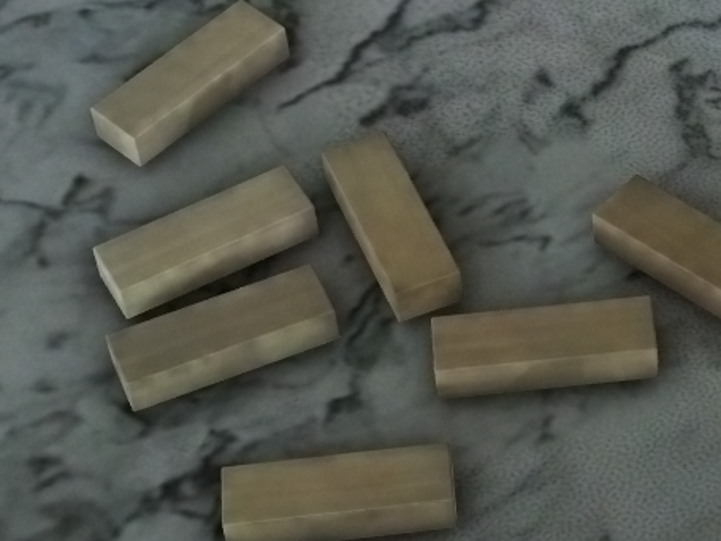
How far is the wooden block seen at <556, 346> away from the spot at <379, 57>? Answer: 174 mm
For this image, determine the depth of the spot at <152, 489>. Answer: 1026 mm
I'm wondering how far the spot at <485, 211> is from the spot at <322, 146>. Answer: 71 mm
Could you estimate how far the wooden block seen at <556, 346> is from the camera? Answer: 1025 mm
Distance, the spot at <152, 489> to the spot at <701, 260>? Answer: 203 mm
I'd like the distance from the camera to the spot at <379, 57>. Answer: 1150 mm
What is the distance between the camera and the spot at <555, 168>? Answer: 1102 mm
